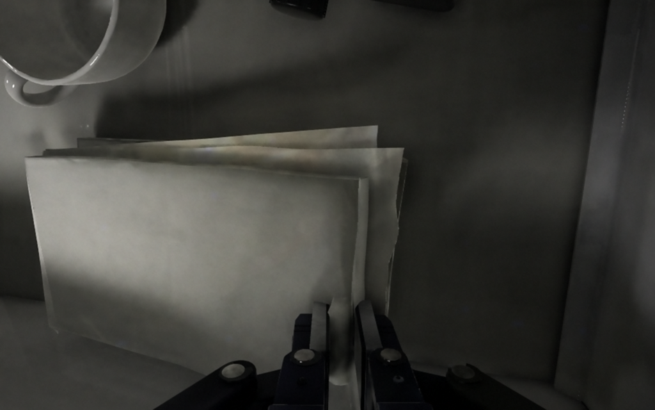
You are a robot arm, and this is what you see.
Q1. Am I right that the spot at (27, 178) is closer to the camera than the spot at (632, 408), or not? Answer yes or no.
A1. No.

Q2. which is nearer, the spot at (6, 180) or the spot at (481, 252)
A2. spot at (481, 252)

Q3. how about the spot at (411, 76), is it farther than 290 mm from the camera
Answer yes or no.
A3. No.

